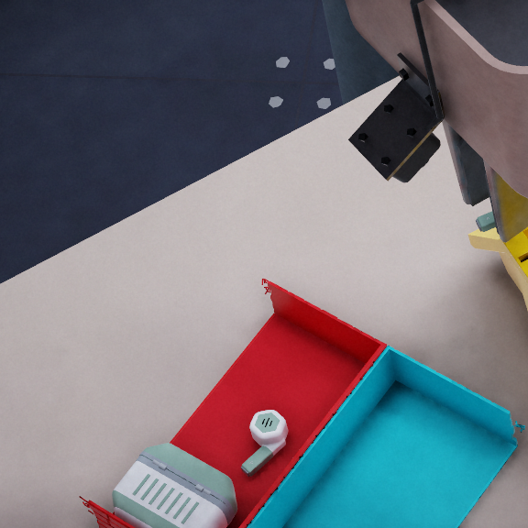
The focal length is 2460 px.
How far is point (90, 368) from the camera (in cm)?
122.1
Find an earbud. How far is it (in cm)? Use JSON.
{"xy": [264, 423], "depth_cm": 117.4}
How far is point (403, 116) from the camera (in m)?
1.02
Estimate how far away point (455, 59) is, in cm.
95.5
